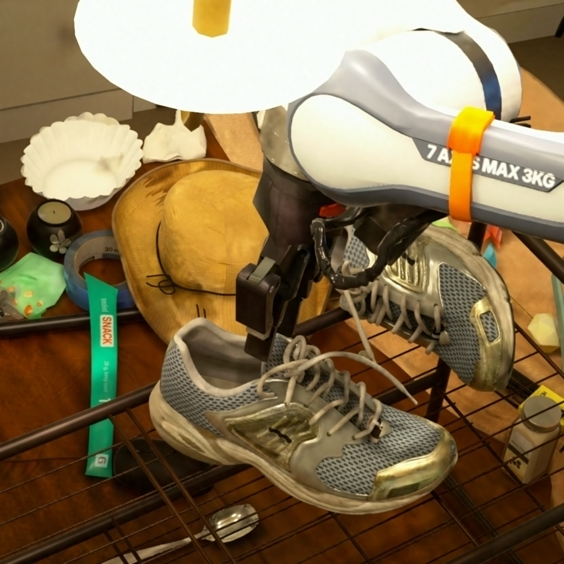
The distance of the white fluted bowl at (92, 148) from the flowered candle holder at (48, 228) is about 0.6 ft.
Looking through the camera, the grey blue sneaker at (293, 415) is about 4.5 ft away.
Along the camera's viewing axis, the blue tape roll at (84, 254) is 6.5 ft out.
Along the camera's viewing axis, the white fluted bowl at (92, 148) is 7.0 ft out.
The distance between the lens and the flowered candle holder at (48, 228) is 6.5 ft.
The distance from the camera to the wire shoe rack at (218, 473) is 5.3 ft.
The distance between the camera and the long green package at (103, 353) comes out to 6.1 ft.
